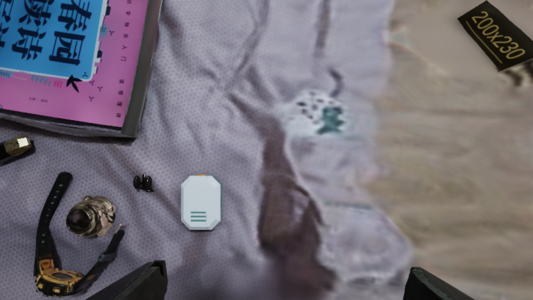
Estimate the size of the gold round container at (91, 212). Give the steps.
Real size ≈ 4.8 cm
Edge pixels: (90, 195), (90, 235)
Size in pixels = 235 - 195 = 40 px
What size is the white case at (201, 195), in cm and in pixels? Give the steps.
Real size ≈ 6.1 cm
Edge pixels: (201, 175), (201, 229)
Size in pixels = 229 - 175 = 54 px
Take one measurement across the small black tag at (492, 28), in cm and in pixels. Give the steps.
Real size ≈ 7.7 cm
Edge pixels: (474, 7), (521, 62)
Size in pixels = sqrt((521 - 474)^2 + (62 - 7)^2) = 72 px
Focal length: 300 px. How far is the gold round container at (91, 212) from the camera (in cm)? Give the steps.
Depth = focal length * real size / size in pixels = 300 * 4.8 / 40 = 36.0 cm
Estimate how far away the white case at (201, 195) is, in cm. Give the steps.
Depth = focal length * real size / size in pixels = 300 * 6.1 / 54 = 33.9 cm
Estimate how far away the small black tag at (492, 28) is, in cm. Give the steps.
Depth = focal length * real size / size in pixels = 300 * 7.7 / 72 = 32.1 cm
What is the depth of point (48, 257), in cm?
34.8
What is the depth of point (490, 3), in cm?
32.2
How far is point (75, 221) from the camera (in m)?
0.34
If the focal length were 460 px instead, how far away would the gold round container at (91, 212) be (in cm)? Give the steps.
Depth = focal length * real size / size in pixels = 460 * 4.8 / 40 = 55.2 cm
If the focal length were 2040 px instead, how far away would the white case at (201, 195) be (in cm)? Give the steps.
Depth = focal length * real size / size in pixels = 2040 * 6.1 / 54 = 230.4 cm
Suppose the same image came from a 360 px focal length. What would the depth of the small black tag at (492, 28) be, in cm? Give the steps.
Depth = focal length * real size / size in pixels = 360 * 7.7 / 72 = 38.5 cm
